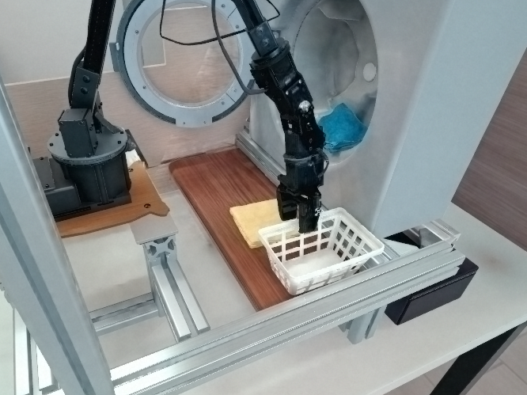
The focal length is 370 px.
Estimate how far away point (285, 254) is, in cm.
56.6
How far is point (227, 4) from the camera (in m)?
0.598
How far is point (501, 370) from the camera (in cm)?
136.0
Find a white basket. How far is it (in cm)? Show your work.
Location: (323, 266)
Endpoints: (270, 264), (368, 230)
Size in the image = √((368 - 270)² + (264 - 230)²) = 104 px
Physical size ≈ 14.8 cm
Depth = focal length · physical size / size in the image = 370 · 14.8 / 104 = 52.7 cm
